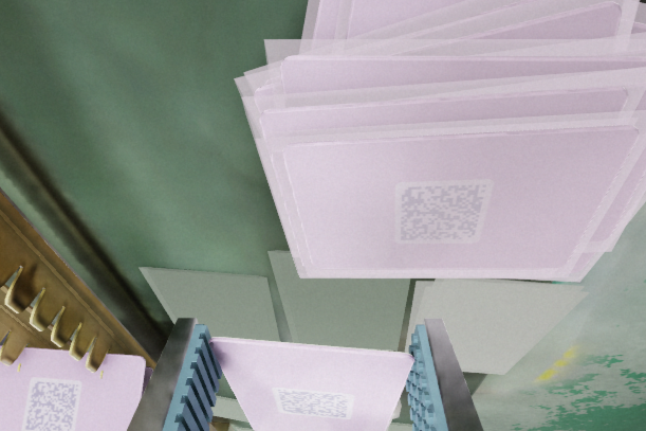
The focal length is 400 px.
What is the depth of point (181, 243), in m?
0.178
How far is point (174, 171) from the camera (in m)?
0.144
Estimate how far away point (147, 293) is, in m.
0.216
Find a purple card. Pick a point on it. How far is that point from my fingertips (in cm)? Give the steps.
Where the fingertips would meet: at (311, 343), depth ~ 11.1 cm
Purple card: at (283, 393), depth ~ 12.8 cm
Ahead = object depth - fingertip depth = 12.8 - 11.1 = 1.7 cm
Right of the fingertips ~ -1.0 cm
Down from the fingertips ~ 1.9 cm
Straight-line distance = sqrt(ahead**2 + right**2 + down**2) = sqrt(1.7**2 + (-1.0)**2 + 1.9**2) = 2.7 cm
